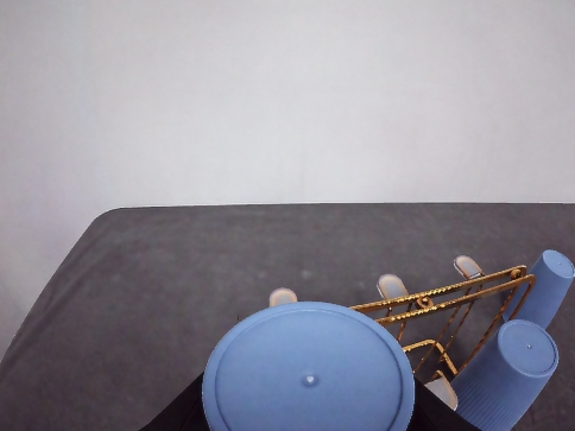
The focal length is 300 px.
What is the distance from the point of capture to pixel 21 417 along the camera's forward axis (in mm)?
197

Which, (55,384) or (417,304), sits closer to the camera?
(417,304)

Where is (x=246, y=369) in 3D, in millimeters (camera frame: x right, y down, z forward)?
(-11, 41, 72)

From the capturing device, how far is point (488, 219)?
54.5 cm

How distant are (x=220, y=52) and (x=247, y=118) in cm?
12.7

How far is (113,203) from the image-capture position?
23.31 inches

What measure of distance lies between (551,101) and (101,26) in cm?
95.9

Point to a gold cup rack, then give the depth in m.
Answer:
[466, 267], 0.225 m

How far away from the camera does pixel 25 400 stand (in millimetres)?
218

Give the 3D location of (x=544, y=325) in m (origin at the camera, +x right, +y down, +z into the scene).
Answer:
(0.349, 0.150, 0.279)

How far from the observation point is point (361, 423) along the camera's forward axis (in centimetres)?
5.8

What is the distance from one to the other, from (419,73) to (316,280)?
1.333 feet

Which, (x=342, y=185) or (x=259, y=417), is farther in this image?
(x=342, y=185)

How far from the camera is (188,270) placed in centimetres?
43.9

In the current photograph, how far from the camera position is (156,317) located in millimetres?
359

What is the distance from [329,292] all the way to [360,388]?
0.343 meters

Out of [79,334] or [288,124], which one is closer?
[79,334]

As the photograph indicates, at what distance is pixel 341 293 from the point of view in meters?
0.398
